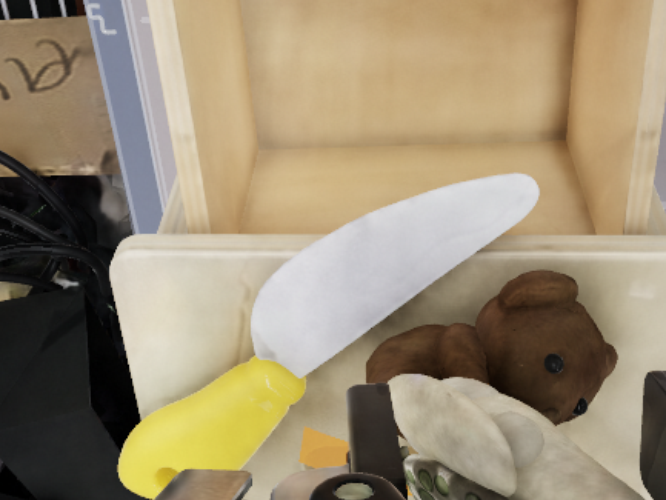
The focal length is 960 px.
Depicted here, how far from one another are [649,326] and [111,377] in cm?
44.7

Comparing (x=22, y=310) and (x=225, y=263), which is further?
(x=22, y=310)

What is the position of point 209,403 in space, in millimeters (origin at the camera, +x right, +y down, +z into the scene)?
(-31, 39, 242)

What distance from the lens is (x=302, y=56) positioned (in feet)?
0.995

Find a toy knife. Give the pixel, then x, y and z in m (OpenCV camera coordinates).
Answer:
(233, 414), at (-0.025, 0.041, 0.241)

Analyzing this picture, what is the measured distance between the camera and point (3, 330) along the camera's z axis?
0.525m

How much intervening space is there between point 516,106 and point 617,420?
107 millimetres

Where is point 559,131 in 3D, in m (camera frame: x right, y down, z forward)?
(0.074, -0.038, 0.313)

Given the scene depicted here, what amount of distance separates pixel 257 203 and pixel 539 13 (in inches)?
4.03

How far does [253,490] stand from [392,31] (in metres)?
0.144

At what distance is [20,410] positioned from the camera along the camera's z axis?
0.496 m

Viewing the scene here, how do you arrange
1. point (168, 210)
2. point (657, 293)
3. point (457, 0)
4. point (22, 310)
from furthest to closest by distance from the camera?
point (22, 310), point (457, 0), point (168, 210), point (657, 293)

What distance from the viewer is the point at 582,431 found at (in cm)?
25.9

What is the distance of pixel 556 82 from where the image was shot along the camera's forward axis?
0.303 metres

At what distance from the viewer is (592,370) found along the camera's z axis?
21.6 centimetres

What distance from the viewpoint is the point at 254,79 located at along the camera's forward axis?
1.012 ft

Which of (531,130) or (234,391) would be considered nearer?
(234,391)

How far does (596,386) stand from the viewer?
8.66 inches
